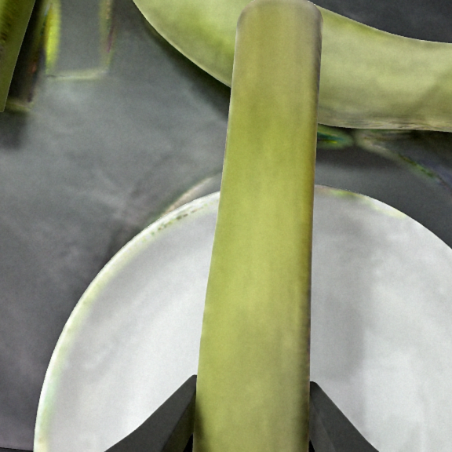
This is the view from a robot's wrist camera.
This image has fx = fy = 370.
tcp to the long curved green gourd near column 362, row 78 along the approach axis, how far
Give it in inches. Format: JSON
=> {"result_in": 3.6}
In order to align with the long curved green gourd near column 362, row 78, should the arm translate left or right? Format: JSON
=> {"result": "right"}
